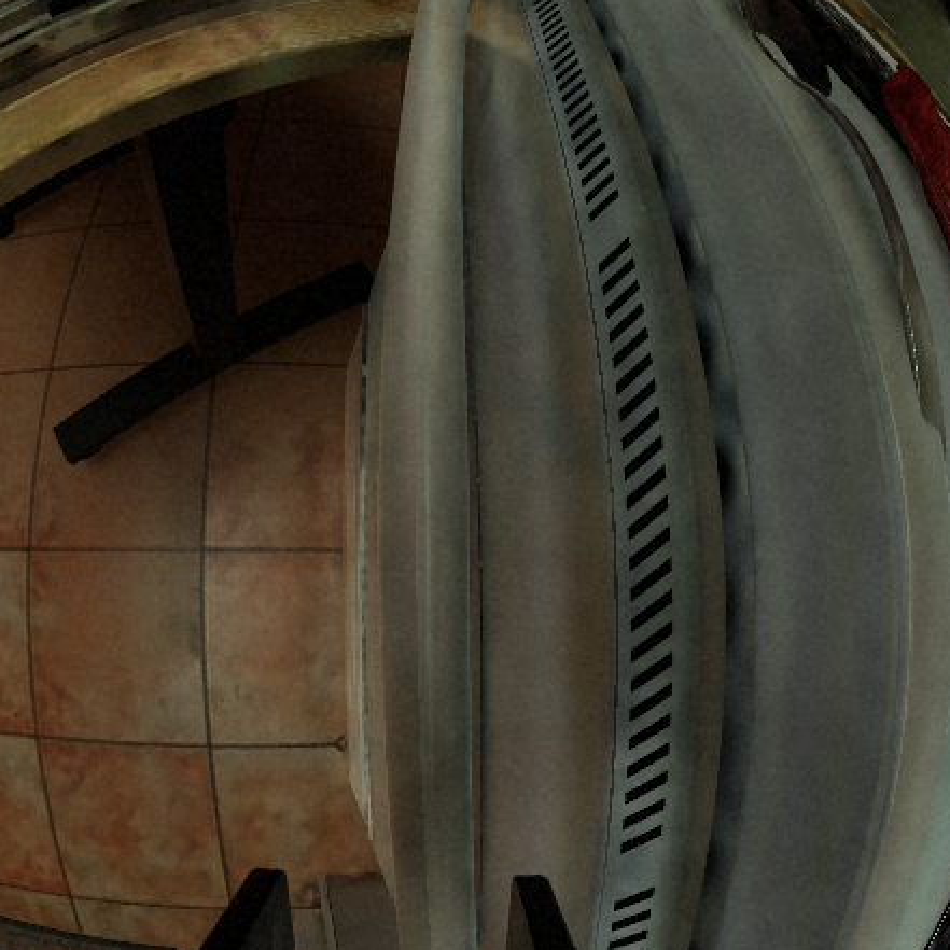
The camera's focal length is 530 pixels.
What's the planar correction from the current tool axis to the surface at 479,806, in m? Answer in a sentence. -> It's 0.030 m to the right and 0.046 m down.
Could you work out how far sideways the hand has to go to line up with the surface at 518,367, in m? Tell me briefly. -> Roughly 0.042 m to the right.
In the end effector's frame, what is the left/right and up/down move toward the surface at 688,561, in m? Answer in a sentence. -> Aligning the claw with the surface at 688,561 in the end effector's frame takes 0.075 m to the right and 0.069 m up.
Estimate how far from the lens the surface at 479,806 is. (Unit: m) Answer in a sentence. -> I'd estimate 0.235 m.
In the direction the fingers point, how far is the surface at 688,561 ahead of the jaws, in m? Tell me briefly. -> 0.043 m more.
